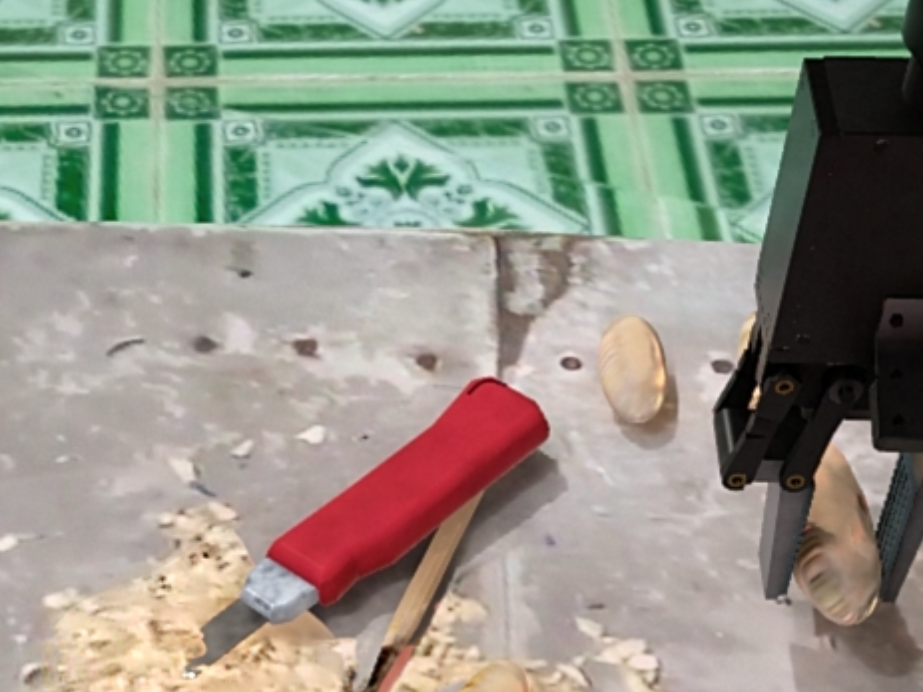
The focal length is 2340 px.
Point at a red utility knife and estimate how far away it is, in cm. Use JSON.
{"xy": [435, 479], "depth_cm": 92.2}
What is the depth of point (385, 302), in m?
1.030
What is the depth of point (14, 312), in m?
1.028
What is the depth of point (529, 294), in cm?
103.3
